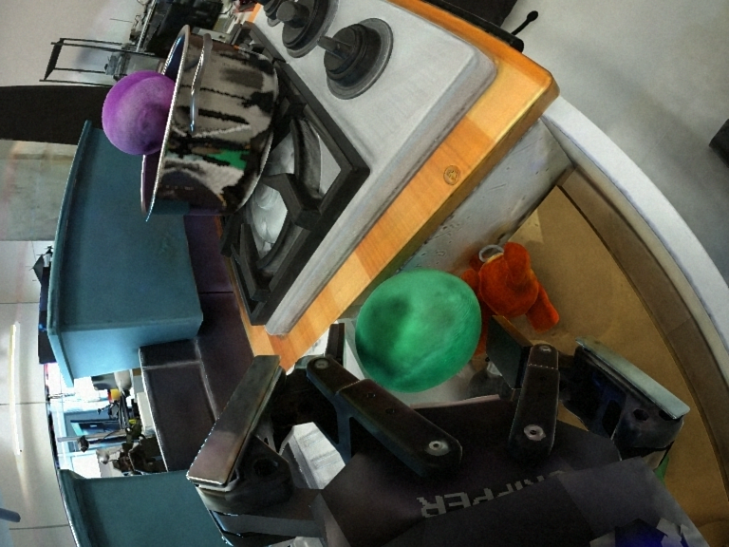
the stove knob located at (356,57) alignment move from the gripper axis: 0.03 m to the left, then 0.14 m up.
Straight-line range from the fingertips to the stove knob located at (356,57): 0.14 m.
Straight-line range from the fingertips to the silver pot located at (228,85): 0.16 m.
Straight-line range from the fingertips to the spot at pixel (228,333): 0.18 m.
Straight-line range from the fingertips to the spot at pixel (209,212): 0.14 m.
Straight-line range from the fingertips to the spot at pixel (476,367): 0.10 m.
